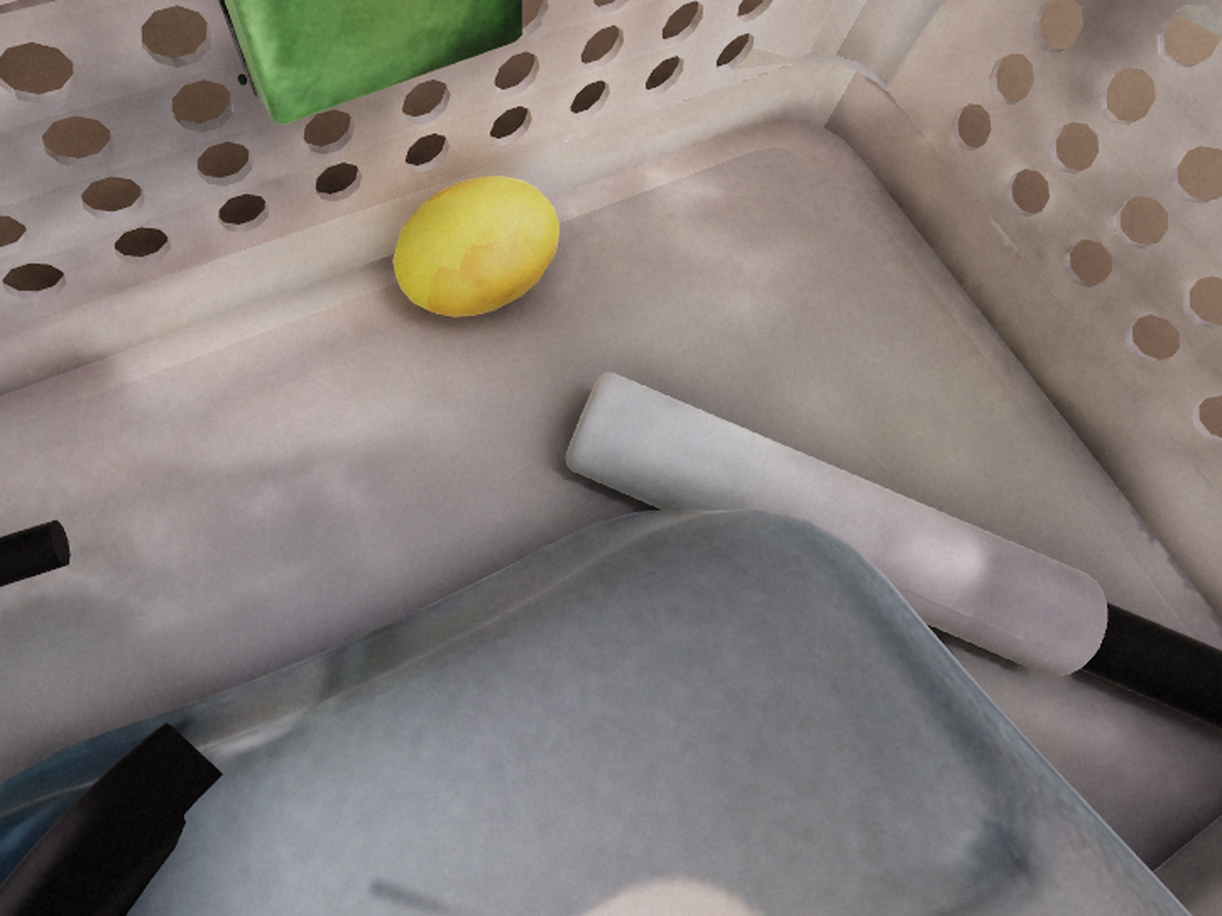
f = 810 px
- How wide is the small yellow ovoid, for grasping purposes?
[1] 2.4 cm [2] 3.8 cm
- 1
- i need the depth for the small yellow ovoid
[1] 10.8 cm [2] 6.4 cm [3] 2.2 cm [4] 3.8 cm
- 1
